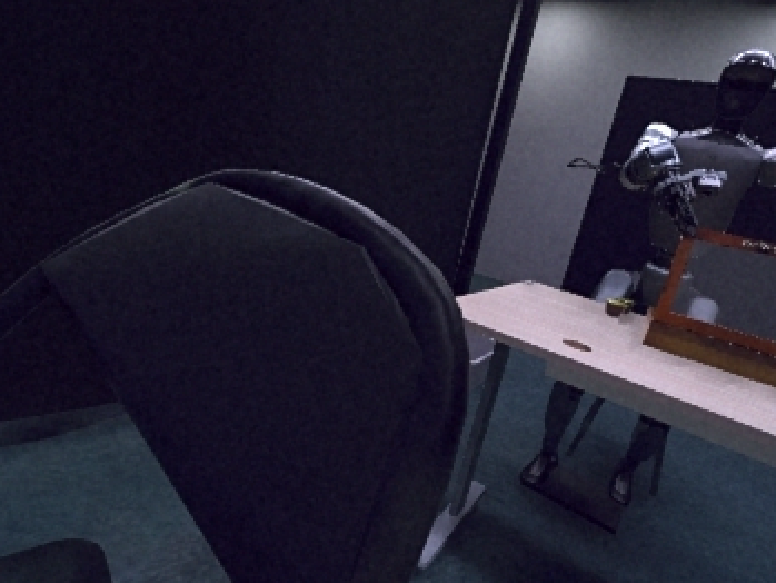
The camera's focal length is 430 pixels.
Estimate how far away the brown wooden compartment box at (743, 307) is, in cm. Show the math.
Physical span: about 23.6 cm
Edges: (723, 371), (764, 242)
Span in the image = sqrt((764 - 723)^2 + (371 - 242)^2) = 135 px
Distance = focal length * physical span / span in the image = 430 * 23.6 / 135 = 75.2 cm
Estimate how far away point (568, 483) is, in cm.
138.1
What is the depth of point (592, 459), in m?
1.596
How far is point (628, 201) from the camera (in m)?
2.389
